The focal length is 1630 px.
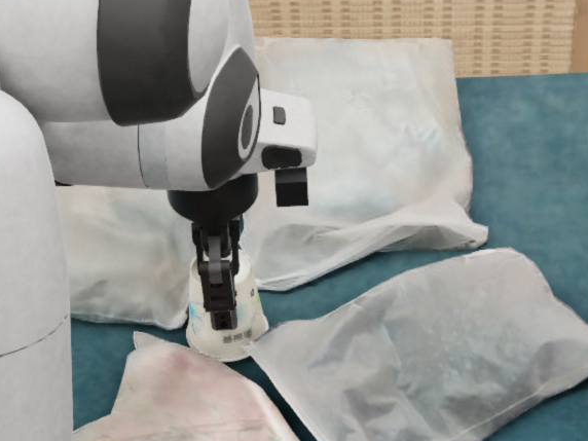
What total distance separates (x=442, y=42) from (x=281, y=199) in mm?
493

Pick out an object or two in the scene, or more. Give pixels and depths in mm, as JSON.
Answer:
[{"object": "grey frosted bag", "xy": [444, 357], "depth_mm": 1328}]

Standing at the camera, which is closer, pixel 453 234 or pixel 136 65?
pixel 136 65

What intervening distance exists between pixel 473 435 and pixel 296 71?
1.596 feet

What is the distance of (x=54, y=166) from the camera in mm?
1147

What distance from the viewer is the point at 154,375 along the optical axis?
1375 mm

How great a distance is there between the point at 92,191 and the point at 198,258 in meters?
0.237

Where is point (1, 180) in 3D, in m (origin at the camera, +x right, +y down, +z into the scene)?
(-0.125, -0.017, 0.693)

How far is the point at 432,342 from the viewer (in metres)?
1.339

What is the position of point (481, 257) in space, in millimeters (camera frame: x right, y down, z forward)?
(167, 33, 1444)

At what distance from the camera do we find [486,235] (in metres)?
1.510

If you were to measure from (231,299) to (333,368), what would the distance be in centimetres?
10.7

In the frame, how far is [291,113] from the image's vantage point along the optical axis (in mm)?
1282

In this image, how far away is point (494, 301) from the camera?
1382 mm

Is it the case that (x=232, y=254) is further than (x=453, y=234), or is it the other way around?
(x=453, y=234)

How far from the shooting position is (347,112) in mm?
1583

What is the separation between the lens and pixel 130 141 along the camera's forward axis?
1126 millimetres

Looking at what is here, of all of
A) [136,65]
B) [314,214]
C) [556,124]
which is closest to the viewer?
[136,65]
